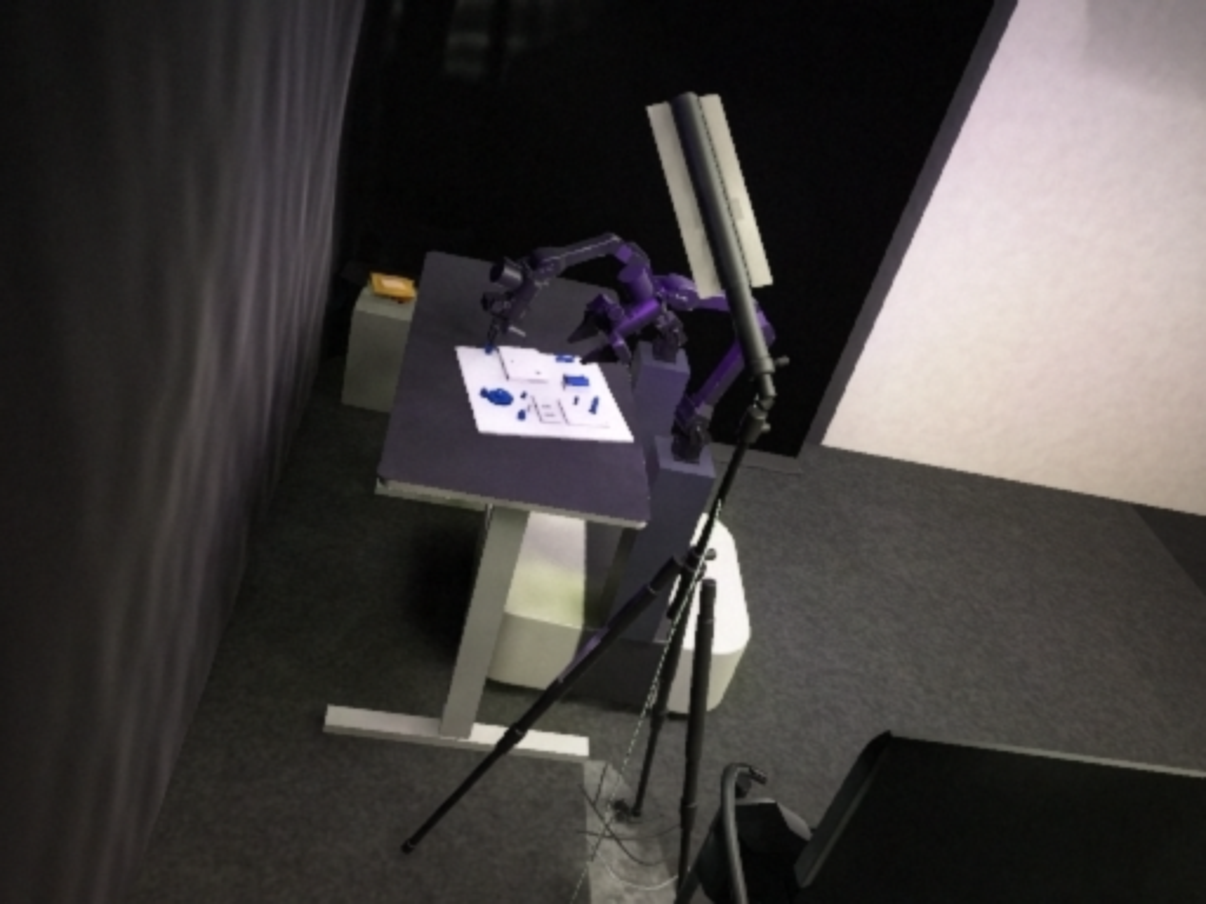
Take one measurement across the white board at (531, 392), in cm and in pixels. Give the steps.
Physical size ≈ 37.9 cm
Opposite edges: (466, 388), (612, 397)
Apparent size = √((612 − 466)² + (397 − 388)²) = 146 px
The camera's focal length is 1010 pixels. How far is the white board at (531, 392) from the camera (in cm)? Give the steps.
Depth = focal length × physical size / apparent size = 1010 × 37.9 / 146 = 262.2 cm
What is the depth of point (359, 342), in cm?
366.2
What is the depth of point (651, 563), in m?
2.56
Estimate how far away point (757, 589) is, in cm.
350.9
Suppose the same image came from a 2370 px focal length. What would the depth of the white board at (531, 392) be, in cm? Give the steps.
Depth = focal length × physical size / apparent size = 2370 × 37.9 / 146 = 615.2 cm
